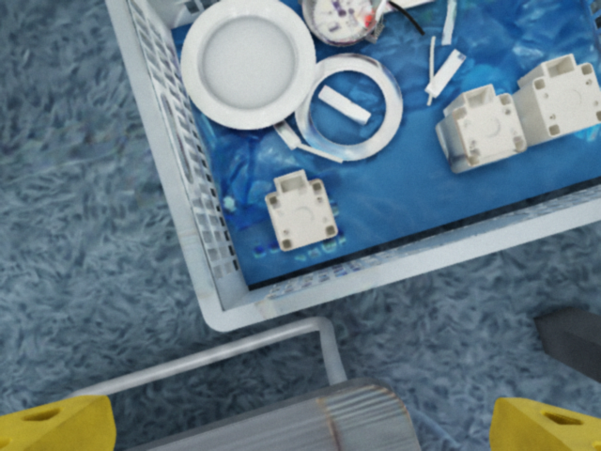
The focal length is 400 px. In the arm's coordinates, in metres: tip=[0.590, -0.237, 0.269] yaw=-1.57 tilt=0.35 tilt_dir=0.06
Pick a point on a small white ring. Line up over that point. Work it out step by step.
Small white ring: pixel (388, 90)
Spot straight below the gripper: (313, 267)
Error right in the picture ≈ 0.083 m
Error up in the picture ≈ 0.198 m
Picture right, in the arm's axes = (cos(yaw), sin(yaw)) = (cos(-1.57), sin(-1.57)) = (0.001, -1.000)
Picture up, in the arm's axes = (-sin(yaw), cos(yaw)) = (1.000, 0.001)
Move = error right · picture right + error up · picture up = 0.083 · (0.001, -1.000) + 0.198 · (1.000, 0.001) = (0.198, -0.083) m
Goal = tip + move = (0.590, -0.237) + (0.198, -0.083) = (0.788, -0.320) m
Distance to move = √(0.198² + (-0.083)²) = 0.215 m
Already lined up (within 0.02 m)? 0.215 ≥ 0.02, so no
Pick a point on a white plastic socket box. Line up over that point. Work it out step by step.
White plastic socket box: pixel (473, 143)
Spot straight below the gripper: (313, 267)
Error right in the picture ≈ 0.159 m
Error up in the picture ≈ 0.129 m
Picture right, in the arm's axes = (cos(yaw), sin(yaw)) = (cos(-1.57), sin(-1.57)) = (0.001, -1.000)
Picture up, in the arm's axes = (-sin(yaw), cos(yaw)) = (1.000, 0.001)
Move = error right · picture right + error up · picture up = 0.159 · (0.001, -1.000) + 0.129 · (1.000, 0.001) = (0.129, -0.159) m
Goal = tip + move = (0.590, -0.237) + (0.129, -0.159) = (0.719, -0.396) m
Distance to move = √(0.129² + (-0.159)²) = 0.205 m
Already lined up (within 0.02 m)? 0.205 ≥ 0.02, so no
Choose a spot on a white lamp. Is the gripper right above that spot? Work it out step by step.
White lamp: pixel (254, 68)
Spot straight below the gripper: (313, 267)
Error right in the picture ≈ -0.065 m
Error up in the picture ≈ 0.221 m
Picture right, in the arm's axes = (cos(yaw), sin(yaw)) = (cos(-1.57), sin(-1.57)) = (0.001, -1.000)
Picture up, in the arm's axes = (-sin(yaw), cos(yaw)) = (1.000, 0.001)
Move = error right · picture right + error up · picture up = -0.065 · (0.001, -1.000) + 0.221 · (1.000, 0.001) = (0.221, 0.065) m
Goal = tip + move = (0.590, -0.237) + (0.221, 0.065) = (0.811, -0.172) m
Distance to move = √(0.221² + 0.065²) = 0.230 m
Lined up (within 0.02 m)? 0.230 ≥ 0.02, so no
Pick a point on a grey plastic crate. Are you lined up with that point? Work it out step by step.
Grey plastic crate: pixel (138, 21)
Spot straight below the gripper: (313, 267)
Error right in the picture ≈ -0.161 m
Error up in the picture ≈ 0.234 m
Picture right, in the arm's axes = (cos(yaw), sin(yaw)) = (cos(-1.57), sin(-1.57)) = (0.001, -1.000)
Picture up, in the arm's axes = (-sin(yaw), cos(yaw)) = (1.000, 0.001)
Move = error right · picture right + error up · picture up = -0.161 · (0.001, -1.000) + 0.234 · (1.000, 0.001) = (0.234, 0.161) m
Goal = tip + move = (0.590, -0.237) + (0.234, 0.161) = (0.824, -0.076) m
Distance to move = √(0.234² + 0.161²) = 0.284 m
Lined up (within 0.02 m)? 0.284 ≥ 0.02, so no
